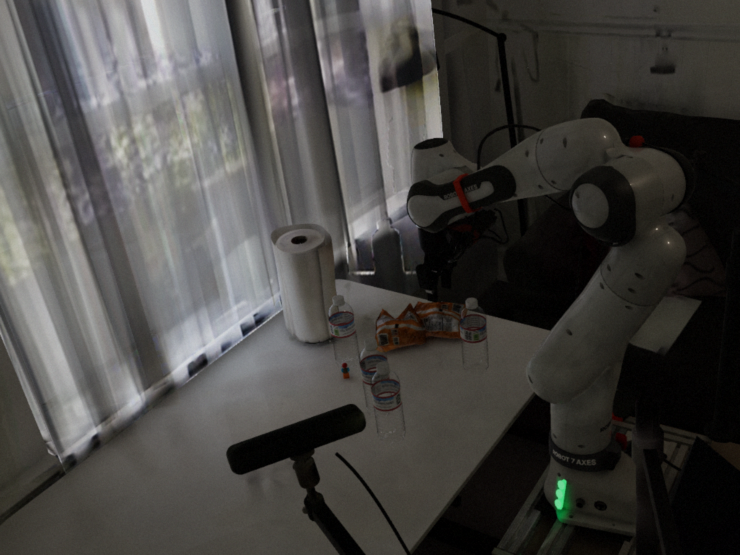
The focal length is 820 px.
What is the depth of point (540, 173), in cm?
134.3
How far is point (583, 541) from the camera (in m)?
1.55
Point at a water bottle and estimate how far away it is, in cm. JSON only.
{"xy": [473, 320], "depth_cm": 189.9}
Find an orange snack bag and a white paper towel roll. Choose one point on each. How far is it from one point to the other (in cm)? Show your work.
Orange snack bag: pixel (392, 329), depth ~ 211.3 cm
White paper towel roll: pixel (297, 274), depth ~ 206.7 cm
Gap across the image ~ 27.8 cm
Depth gap = 211.3 - 206.7 = 4.6 cm
Straight-line distance = sqrt(gap across the image**2 + depth gap**2) = sqrt(27.8**2 + 4.6**2) = 28.2 cm
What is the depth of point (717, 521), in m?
1.39
